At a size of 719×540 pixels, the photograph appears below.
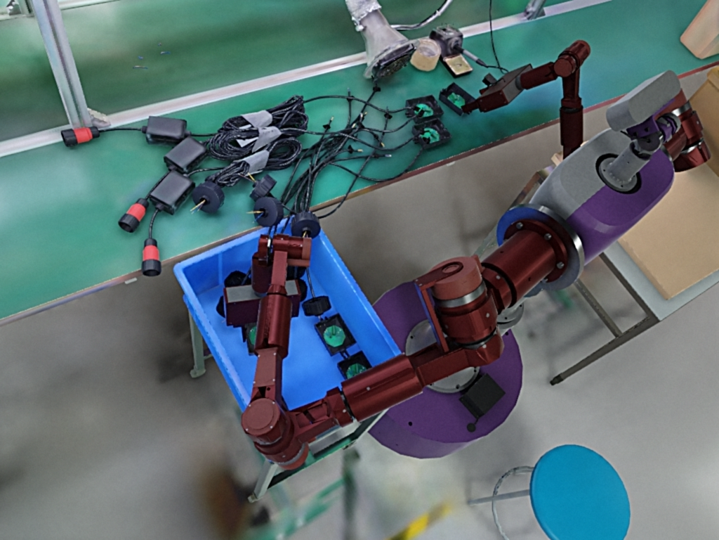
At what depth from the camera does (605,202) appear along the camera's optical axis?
3.288 ft

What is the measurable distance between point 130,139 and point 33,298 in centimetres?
45.7

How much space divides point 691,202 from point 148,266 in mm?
1727

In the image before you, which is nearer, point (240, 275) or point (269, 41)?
point (240, 275)

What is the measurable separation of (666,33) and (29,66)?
6.938 ft

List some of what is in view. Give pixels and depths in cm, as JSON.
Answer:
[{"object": "black driver box", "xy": [178, 131], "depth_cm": 140.4}, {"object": "trolley", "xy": [643, 292], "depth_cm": 173.8}, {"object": "flexible tube", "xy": [383, 55], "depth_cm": 154.4}]

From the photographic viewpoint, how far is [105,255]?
1259 millimetres

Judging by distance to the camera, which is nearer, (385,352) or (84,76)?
(385,352)

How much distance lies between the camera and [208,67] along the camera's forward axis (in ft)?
5.188

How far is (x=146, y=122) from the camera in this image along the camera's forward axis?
4.755 feet

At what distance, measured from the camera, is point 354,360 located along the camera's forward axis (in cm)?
143.8

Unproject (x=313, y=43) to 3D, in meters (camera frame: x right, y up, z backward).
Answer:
(-0.137, 0.674, -1.713)

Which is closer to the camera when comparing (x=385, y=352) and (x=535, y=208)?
(x=535, y=208)

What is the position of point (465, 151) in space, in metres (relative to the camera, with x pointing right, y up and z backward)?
(0.302, 0.336, -1.633)

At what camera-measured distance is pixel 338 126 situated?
1.576 metres

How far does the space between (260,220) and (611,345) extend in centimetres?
125.5

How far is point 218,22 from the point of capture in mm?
1672

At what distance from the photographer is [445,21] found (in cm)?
189.2
